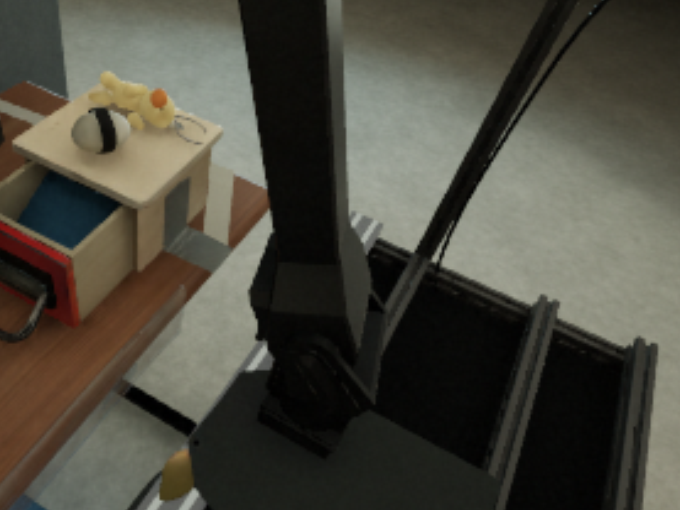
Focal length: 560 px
**Question:** Camera distance of the wooden drawer box at (136,172)?
**Answer:** 0.49 m or so.

**Question:** As seen in the photo, which lies farther from the camera: the white toy sushi at (89,136) or the yellow plush duck at (136,96)?
**Answer:** The yellow plush duck sits farther back.

**Question:** For this image, determine the depth of the point at (298,408).
**Answer:** The camera is 0.41 m from the point at (298,408).

**Question:** Please report the distance between the lens and the point at (610,253).
**Answer:** Depth: 1.96 m.

